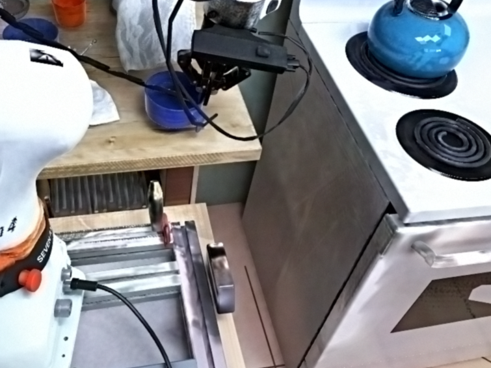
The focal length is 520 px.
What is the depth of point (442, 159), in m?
0.928
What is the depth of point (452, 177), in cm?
91.0
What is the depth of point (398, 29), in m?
1.048
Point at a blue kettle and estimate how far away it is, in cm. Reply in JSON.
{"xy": [397, 36], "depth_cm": 104.9}
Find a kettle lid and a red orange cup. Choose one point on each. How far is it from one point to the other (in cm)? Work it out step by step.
Kettle lid: pixel (428, 6), depth ≈ 104.7 cm
Red orange cup: pixel (71, 8), depth ≈ 109.5 cm
Difference across the image ≈ 73.4 cm
Depth difference = 109.5 − 104.7 = 4.8 cm
Total distance = √(difference across the image² + depth difference²) = √(73.4² + 4.8²) = 73.6 cm
